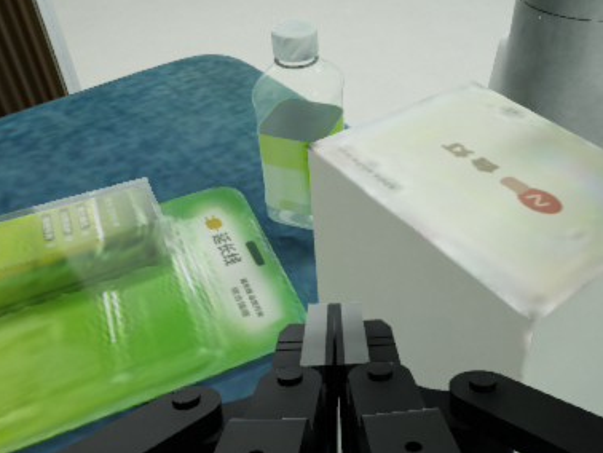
The left/right gap between the gripper fingers and the spot at pixel <265, 142> measures 5.0 centimeters left.
Before approaching the spot at pixel <458, 106>, the arm must first move 4.9 centimeters right and 5.7 centimeters up.
The approach depth from the fingertips to the spot at pixel <265, 142> is about 30.1 centimeters.
